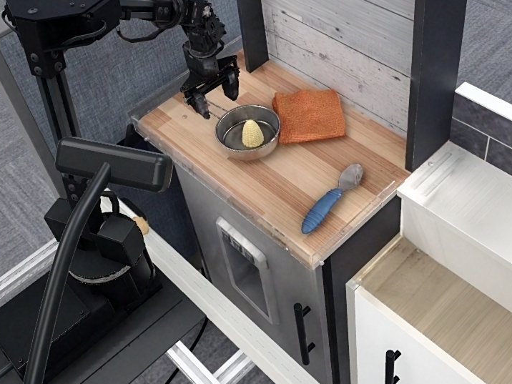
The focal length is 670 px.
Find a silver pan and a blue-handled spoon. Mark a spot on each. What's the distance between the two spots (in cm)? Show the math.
Silver pan: at (231, 129), depth ~ 101.8 cm
Blue-handled spoon: at (312, 222), depth ~ 86.5 cm
Difference across the image ~ 16.1 cm
Depth difference = 101.8 - 86.5 = 15.3 cm
Distance = sqrt(difference across the image**2 + depth difference**2) = sqrt(16.1**2 + 15.3**2) = 22.2 cm
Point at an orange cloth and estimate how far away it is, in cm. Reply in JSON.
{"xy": [299, 123], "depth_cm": 99.7}
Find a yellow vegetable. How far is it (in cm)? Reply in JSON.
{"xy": [257, 139], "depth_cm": 97.7}
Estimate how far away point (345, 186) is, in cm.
91.0
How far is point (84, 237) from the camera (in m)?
0.757
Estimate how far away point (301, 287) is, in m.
0.940
